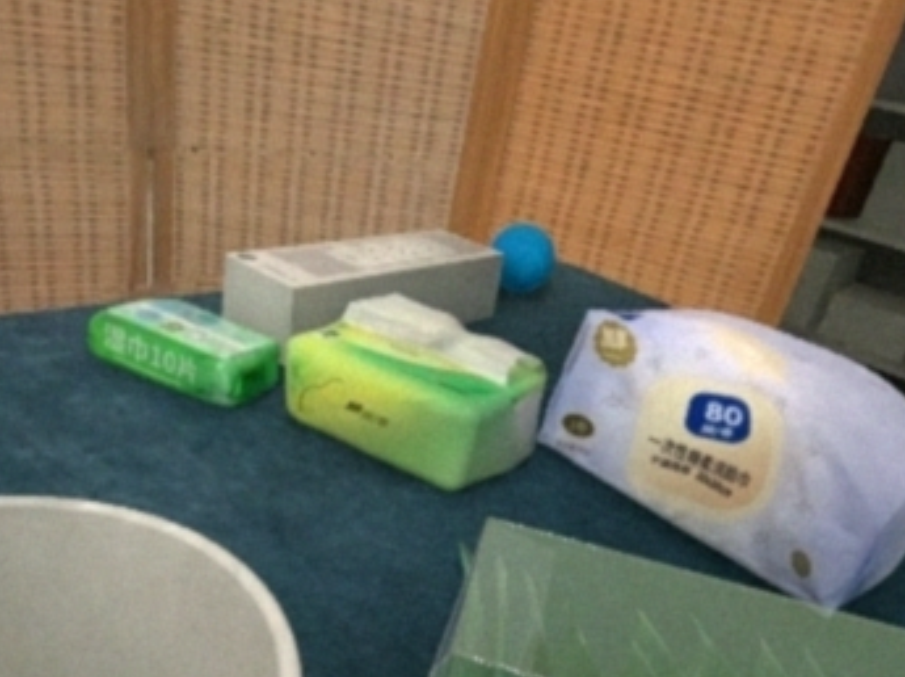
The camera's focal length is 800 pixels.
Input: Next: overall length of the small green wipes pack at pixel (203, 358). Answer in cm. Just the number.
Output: 12.6
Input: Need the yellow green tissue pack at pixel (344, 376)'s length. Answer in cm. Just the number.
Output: 16.0
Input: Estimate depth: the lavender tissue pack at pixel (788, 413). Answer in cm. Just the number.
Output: 41.8
